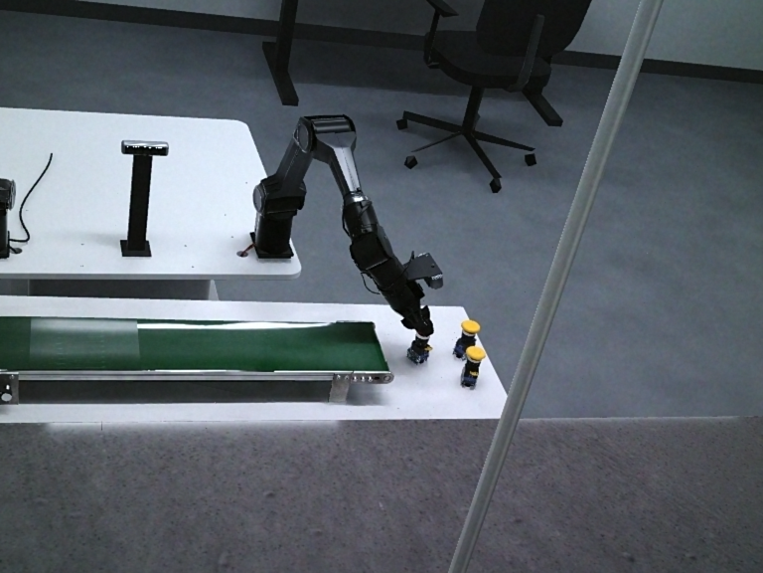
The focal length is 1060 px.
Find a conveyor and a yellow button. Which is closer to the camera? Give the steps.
Conveyor: pixel (7, 378), depth ≈ 171.0 cm
Yellow button: pixel (471, 367), depth ≈ 199.7 cm
Comparison: 171.0 < 199.7
Closer: conveyor
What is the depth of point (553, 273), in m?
0.78
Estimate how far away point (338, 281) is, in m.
3.61
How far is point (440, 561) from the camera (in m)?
1.51
